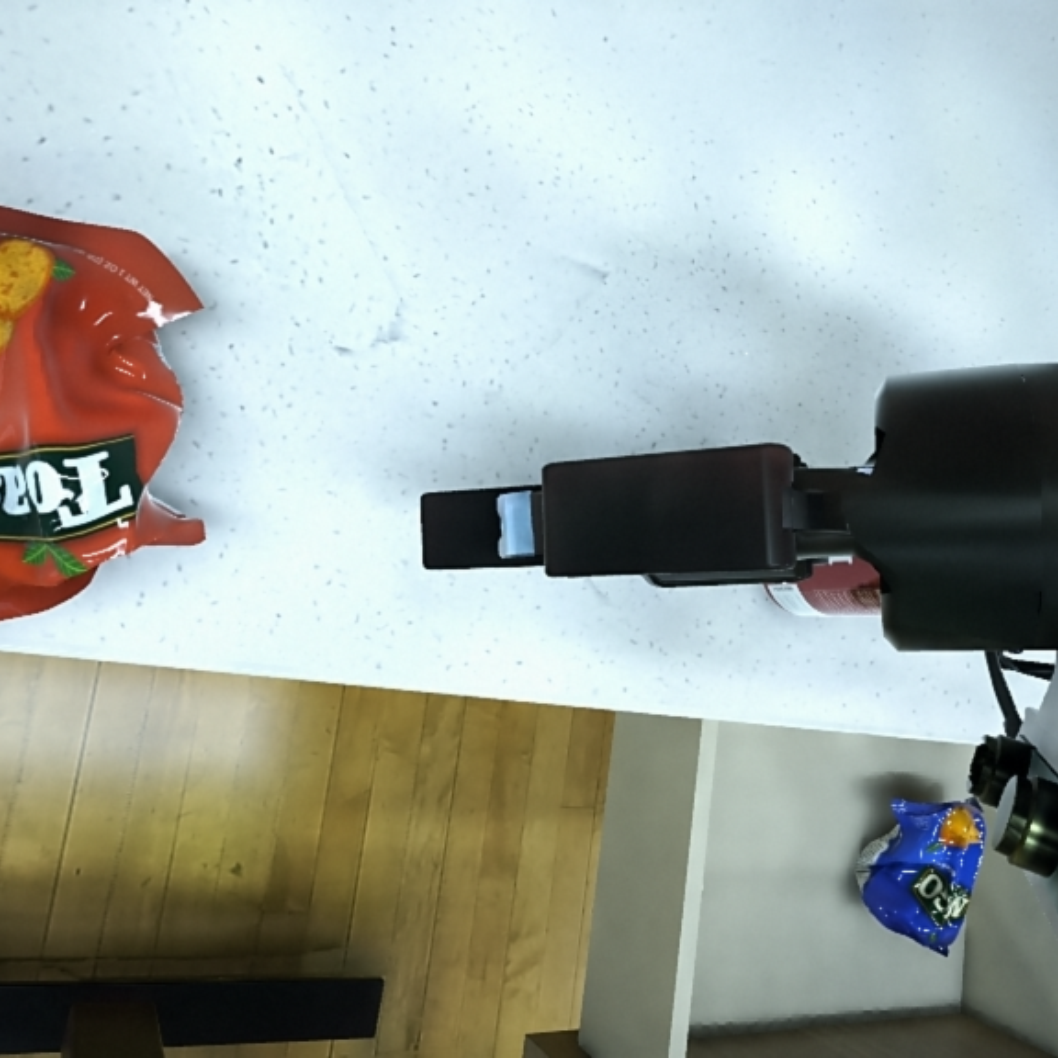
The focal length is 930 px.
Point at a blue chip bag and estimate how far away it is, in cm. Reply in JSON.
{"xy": [922, 871], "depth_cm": 70.1}
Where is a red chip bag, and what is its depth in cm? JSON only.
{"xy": [39, 460], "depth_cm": 28.1}
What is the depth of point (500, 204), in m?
0.440
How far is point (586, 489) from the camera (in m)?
0.212
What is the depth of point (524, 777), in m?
1.347
